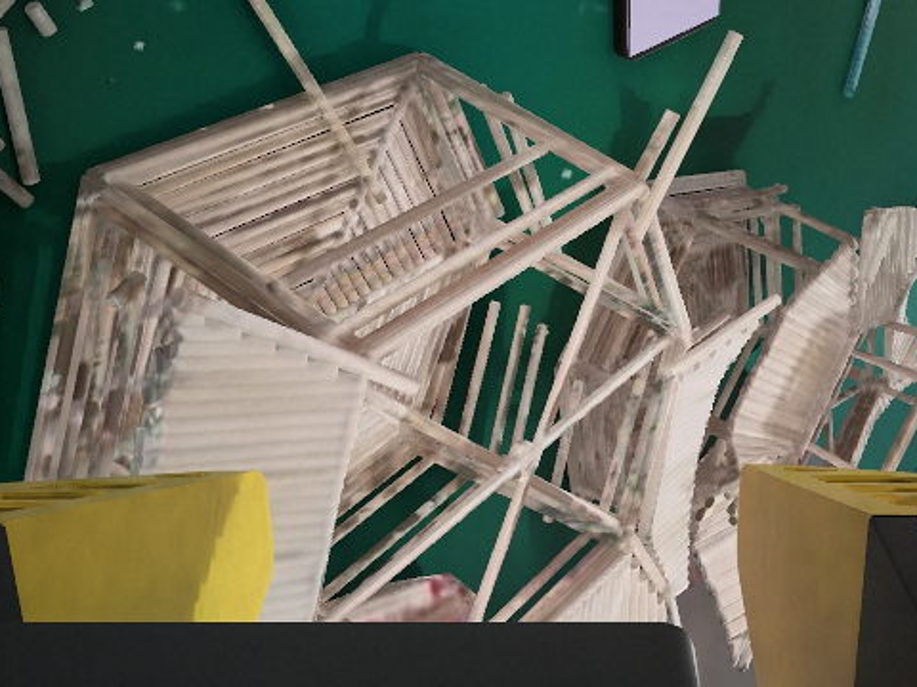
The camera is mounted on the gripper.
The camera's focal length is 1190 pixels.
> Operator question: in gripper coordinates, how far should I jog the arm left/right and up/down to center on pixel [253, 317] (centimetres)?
7.3 centimetres left; 1.7 centimetres down
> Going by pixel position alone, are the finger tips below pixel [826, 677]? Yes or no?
No
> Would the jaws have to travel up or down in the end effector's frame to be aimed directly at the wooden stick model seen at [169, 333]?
Down
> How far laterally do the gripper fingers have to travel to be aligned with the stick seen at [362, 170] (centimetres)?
7.6 centimetres left
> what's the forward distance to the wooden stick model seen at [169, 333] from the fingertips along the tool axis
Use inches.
Roughly 4.9 inches
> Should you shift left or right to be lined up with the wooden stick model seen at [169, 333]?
Left
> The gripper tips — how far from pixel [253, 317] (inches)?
Roughly 6.2 inches
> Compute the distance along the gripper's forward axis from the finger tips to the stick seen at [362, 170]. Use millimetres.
Roughly 293 millimetres
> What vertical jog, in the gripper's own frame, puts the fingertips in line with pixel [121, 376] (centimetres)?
5.4 centimetres down
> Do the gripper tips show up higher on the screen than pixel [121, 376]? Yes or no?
No
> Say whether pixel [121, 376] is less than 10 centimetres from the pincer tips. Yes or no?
No
